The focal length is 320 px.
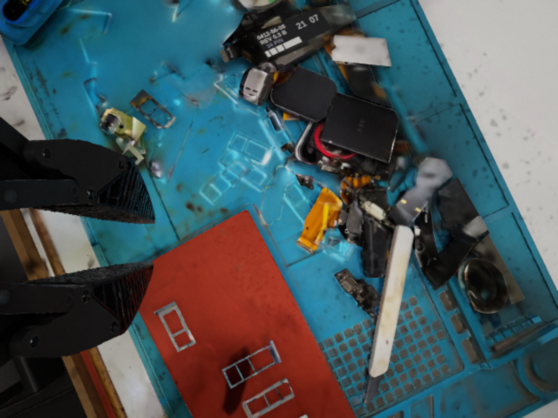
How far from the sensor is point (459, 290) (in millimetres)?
244

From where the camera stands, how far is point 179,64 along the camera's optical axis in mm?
246

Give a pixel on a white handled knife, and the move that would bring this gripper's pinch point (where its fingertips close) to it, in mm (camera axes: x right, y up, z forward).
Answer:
[384,351], offset (155, -83, 41)

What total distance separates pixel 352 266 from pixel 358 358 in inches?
2.68

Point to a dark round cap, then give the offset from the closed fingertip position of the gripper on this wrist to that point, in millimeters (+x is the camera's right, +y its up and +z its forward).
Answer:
[476,288], offset (224, -39, 46)

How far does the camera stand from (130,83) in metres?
0.244

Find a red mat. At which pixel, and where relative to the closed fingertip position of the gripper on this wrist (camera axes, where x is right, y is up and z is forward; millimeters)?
(231,271), offset (44, -25, 42)

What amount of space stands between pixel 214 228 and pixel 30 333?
145 millimetres

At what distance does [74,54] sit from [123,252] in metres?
0.154

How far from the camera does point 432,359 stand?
0.243 metres

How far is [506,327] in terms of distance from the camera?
241 millimetres

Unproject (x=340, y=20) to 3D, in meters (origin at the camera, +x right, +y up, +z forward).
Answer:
(0.046, 0.141, 0.243)

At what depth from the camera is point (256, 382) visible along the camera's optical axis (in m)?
0.232

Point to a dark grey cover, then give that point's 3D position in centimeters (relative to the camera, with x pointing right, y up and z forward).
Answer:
(305, 84), at (2.0, 9.2, 24.0)

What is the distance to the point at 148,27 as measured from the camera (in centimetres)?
24.6

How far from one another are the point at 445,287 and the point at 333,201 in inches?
4.17

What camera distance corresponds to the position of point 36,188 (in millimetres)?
98

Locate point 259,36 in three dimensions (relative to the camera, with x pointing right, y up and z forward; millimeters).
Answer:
(-14, 127, 239)
